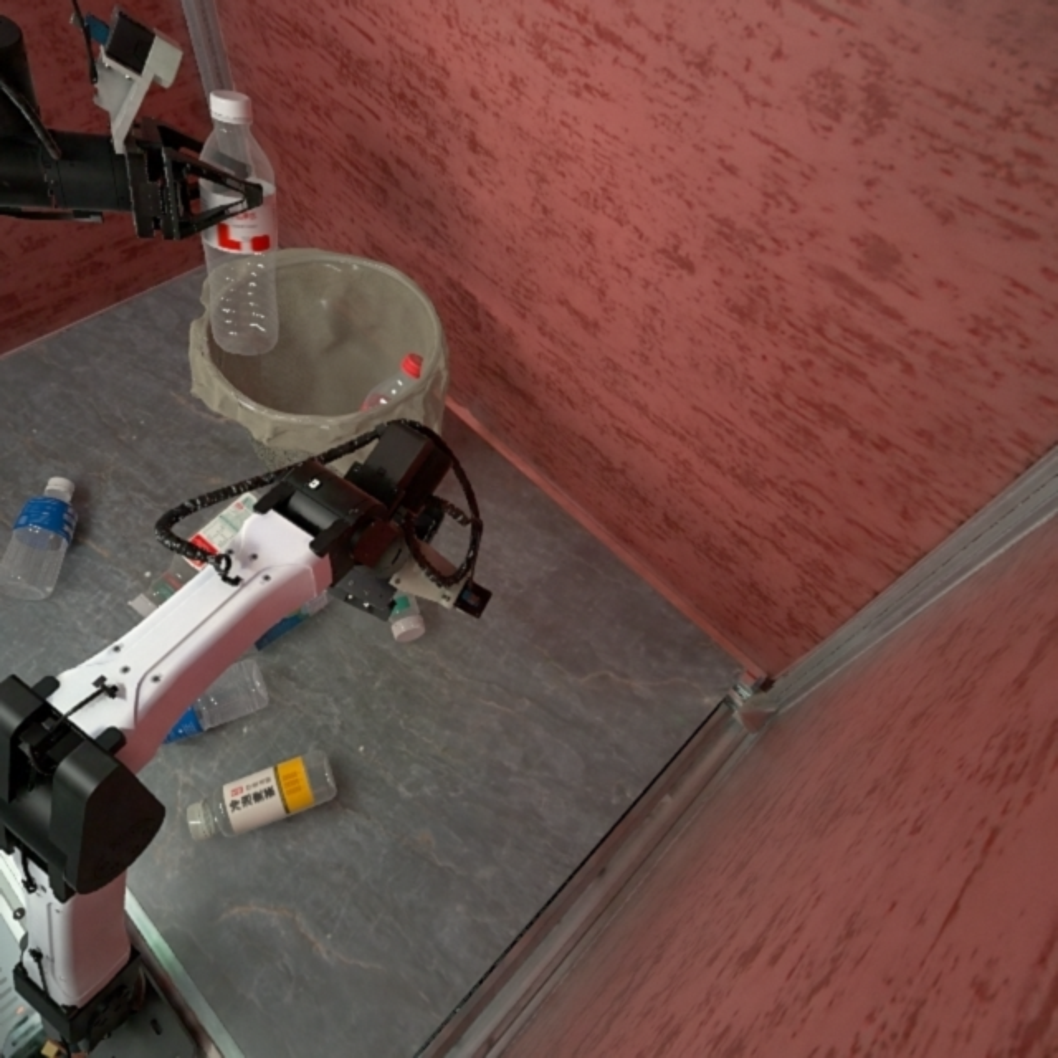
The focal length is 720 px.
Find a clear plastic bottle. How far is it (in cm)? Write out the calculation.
Location: (232, 301)
Edge pixels: (237, 124), (242, 355)
Span in the image = sqrt((242 - 237)^2 + (355 - 124)^2) = 231 px
Actual span: about 20.0 cm
Distance from the camera = focal length * actual span / span in the image = 720 * 20.0 / 231 = 62.3 cm
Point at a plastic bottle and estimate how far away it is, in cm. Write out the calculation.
Location: (255, 797)
Edge pixels: (259, 772), (277, 819)
Span in the image = sqrt((277 - 259)^2 + (819 - 772)^2) = 50 px
Actual span: about 5.3 cm
Distance from the camera = focal length * actual span / span in the image = 720 * 5.3 / 50 = 76.3 cm
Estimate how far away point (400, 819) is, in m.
0.82
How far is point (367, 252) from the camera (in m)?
1.10
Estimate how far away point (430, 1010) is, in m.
0.73
